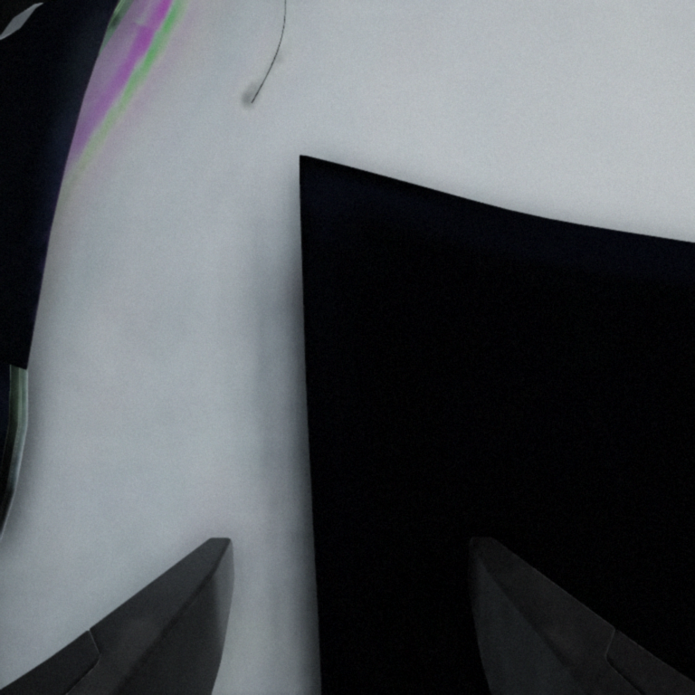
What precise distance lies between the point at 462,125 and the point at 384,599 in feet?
0.410

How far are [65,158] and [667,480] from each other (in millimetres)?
152

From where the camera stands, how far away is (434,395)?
0.137m

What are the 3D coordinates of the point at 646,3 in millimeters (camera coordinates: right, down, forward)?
(94, -108, 192)

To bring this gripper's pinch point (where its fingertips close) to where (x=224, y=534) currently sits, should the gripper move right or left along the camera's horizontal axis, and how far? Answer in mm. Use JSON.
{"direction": "left", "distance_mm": 28}

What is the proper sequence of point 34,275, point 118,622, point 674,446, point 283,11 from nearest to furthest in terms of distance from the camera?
point 118,622 < point 34,275 < point 674,446 < point 283,11

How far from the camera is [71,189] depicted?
149mm

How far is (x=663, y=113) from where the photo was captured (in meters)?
0.183

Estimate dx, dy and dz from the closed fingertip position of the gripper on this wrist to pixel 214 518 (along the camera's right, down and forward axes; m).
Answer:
(-0.031, -0.003, 0.021)

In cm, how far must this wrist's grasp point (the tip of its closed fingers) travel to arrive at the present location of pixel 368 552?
1.3

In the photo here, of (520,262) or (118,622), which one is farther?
(520,262)

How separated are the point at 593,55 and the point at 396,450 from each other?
13.6 centimetres

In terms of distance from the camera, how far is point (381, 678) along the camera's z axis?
0.414ft

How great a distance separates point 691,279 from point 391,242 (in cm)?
8.0

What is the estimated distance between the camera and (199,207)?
153 mm

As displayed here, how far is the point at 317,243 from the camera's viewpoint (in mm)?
136

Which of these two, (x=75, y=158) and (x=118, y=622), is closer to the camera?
(x=118, y=622)

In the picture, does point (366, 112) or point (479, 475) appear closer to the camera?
point (479, 475)

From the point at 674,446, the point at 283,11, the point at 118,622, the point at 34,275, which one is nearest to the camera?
the point at 118,622

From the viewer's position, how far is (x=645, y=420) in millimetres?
147

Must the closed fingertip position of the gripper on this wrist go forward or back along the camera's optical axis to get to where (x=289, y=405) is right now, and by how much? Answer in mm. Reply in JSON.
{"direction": "forward", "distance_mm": 29}

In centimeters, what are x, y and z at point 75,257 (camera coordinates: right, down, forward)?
(-6.5, -2.1, 14.5)

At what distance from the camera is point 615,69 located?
18.4 cm

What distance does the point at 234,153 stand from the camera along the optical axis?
15.8cm

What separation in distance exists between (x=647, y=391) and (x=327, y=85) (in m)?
0.115

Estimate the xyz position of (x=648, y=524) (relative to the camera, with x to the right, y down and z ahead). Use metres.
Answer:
(0.070, 0.041, 0.143)

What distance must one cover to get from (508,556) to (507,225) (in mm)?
80
